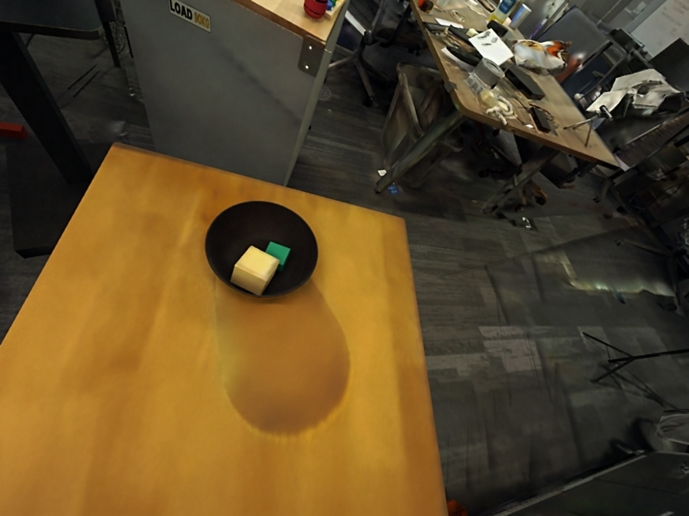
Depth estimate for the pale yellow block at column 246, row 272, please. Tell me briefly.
Around 41.5cm.

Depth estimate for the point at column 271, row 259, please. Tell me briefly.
Around 45.0cm.

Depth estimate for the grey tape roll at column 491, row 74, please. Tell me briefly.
Around 123.2cm.

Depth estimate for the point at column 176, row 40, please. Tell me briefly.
Around 67.1cm.

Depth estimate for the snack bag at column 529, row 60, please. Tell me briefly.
Around 174.8cm.

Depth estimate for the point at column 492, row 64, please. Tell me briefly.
Around 128.5cm.

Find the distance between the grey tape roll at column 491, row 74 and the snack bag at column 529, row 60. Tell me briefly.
Best guess: 84.6cm.

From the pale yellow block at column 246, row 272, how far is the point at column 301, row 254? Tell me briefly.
Around 11.3cm, point to point.

